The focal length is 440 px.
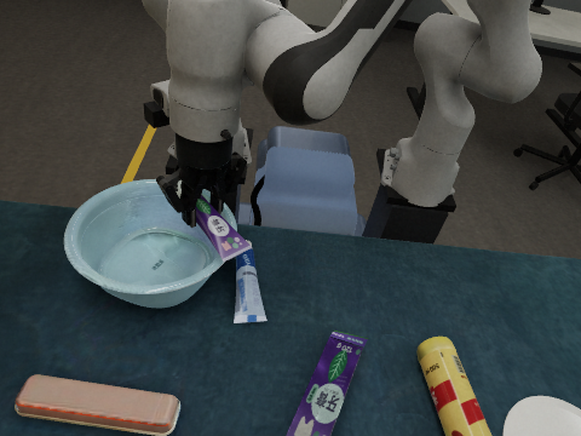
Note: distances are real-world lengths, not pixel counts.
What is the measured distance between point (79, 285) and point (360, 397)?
48.4 centimetres

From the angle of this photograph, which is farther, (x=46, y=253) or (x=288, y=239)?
(x=288, y=239)

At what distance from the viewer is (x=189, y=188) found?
0.649 meters

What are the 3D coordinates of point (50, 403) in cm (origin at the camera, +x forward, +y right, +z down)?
(57.6, -30.0, 23.4)

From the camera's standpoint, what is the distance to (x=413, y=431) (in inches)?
24.71

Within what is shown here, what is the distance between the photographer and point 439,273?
869mm

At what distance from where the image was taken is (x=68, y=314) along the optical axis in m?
0.699

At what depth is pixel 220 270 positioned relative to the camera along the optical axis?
0.799 meters

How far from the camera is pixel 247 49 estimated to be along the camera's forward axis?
20.48 inches

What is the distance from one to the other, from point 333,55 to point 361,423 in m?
0.504

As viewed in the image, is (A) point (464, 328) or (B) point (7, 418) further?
(A) point (464, 328)

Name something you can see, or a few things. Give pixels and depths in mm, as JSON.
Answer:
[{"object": "purple toothpaste box", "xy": [331, 379], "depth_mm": 633}, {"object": "yellow bottle", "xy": [460, 417], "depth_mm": 592}, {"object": "pink case", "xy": [164, 412], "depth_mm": 583}, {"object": "toothpaste tube", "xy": [211, 223], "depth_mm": 671}]

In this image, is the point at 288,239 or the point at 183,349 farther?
the point at 288,239

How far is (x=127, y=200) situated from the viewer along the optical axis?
800 millimetres

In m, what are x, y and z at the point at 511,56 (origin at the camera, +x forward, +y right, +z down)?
(0.736, 0.389, -0.284)

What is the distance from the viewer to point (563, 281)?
901mm

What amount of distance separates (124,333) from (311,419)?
313mm

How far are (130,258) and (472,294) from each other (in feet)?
2.123
